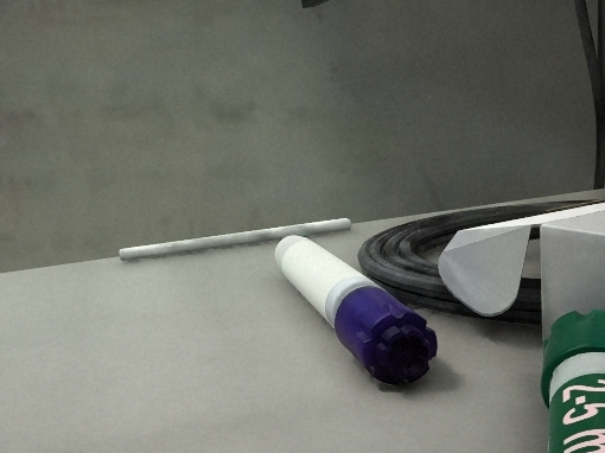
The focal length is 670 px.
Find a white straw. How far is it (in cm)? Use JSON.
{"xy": [258, 234], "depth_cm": 35.9}
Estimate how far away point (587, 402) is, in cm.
10.6
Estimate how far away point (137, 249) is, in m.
0.353
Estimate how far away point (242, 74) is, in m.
0.911
